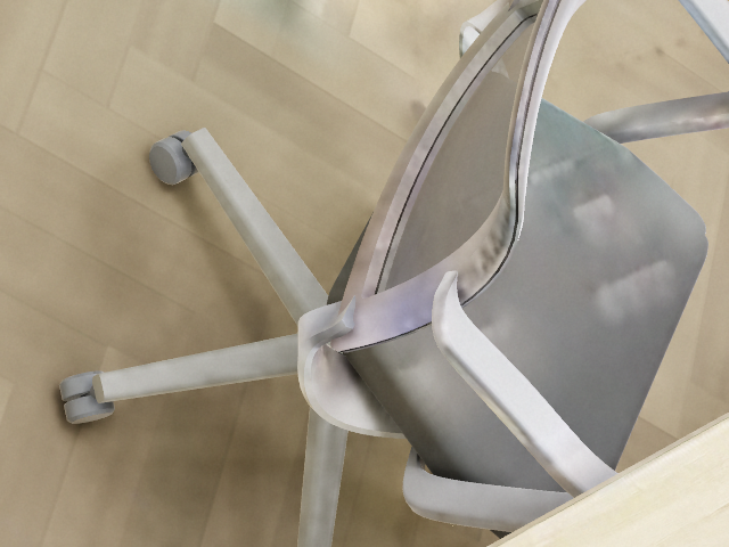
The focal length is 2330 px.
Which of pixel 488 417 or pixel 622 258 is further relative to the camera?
pixel 622 258

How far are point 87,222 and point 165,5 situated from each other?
1.041 feet

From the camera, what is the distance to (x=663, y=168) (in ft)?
10.646

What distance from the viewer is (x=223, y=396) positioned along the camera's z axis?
2.703m

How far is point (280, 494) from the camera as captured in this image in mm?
2711

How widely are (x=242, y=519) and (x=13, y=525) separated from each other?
11.57 inches

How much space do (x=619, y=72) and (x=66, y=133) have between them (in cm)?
90.9

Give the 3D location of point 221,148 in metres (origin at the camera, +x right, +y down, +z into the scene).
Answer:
(-0.172, -0.150, 2.802)

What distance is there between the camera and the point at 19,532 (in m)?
2.498

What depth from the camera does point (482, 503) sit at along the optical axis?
225.2 centimetres

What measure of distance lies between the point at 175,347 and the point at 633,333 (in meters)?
0.546

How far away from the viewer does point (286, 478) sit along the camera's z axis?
8.932 ft

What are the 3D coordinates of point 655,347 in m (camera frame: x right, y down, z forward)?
(0.311, 0.079, 2.486)

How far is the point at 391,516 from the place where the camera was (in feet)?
9.175

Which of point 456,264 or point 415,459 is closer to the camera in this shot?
point 456,264

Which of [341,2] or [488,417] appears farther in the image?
[341,2]

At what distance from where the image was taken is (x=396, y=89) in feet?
9.825
